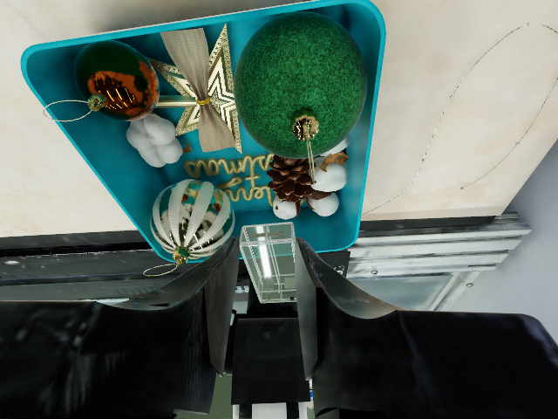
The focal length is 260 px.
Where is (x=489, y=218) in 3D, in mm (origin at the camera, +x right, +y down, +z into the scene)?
(246, 11, 298)

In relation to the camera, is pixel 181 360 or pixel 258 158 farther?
pixel 258 158

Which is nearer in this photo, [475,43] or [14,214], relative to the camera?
[475,43]

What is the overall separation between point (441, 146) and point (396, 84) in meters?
0.08

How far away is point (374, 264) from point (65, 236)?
0.41m

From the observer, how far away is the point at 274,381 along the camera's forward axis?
21.4 centimetres

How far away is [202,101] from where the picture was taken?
0.18 meters

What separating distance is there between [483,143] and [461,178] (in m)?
0.04

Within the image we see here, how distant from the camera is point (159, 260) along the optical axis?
34.3cm

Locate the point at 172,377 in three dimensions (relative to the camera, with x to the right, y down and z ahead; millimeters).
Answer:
(-26, 41, 62)

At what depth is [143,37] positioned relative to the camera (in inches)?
6.47

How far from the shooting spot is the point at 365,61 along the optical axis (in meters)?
0.14

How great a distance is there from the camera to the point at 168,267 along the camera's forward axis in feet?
1.17

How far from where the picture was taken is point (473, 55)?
175 mm

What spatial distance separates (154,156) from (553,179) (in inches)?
15.77

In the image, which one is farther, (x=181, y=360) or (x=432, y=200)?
(x=432, y=200)

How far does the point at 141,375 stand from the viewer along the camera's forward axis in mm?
47
